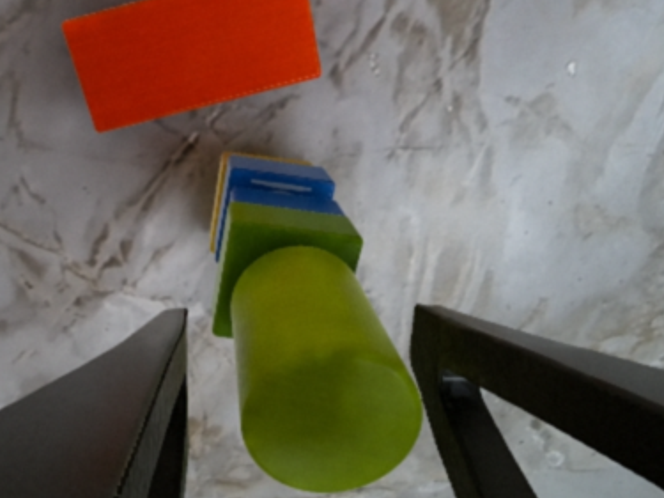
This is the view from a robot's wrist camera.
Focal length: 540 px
hey which is further back, the green square block at column 330, row 231 or the blue square block at column 284, row 174
Answer:
The blue square block.
Are the camera and the lime green round block at column 346, row 371 separated by more than 16 cm?
Answer:
Nope.
From the camera's viewpoint, is the point at column 537, row 112 closer in than the red block at column 209, row 64?
Answer:
Nope.
From the camera's point of view, is the point at column 225, row 466 more than 50 cm away?
Answer:
Nope.
depth of the point at column 618, row 160
Answer:
19.4 cm.
Which is farther away in this picture, the point at column 464, row 211 or the point at column 360, row 389?
Answer:
The point at column 464, row 211.
what is distance of the point at column 344, row 238 to the camera
Answer:
11.8 cm.
what is distance of the point at column 464, row 417 to the camera
Answer:
10.2 cm.
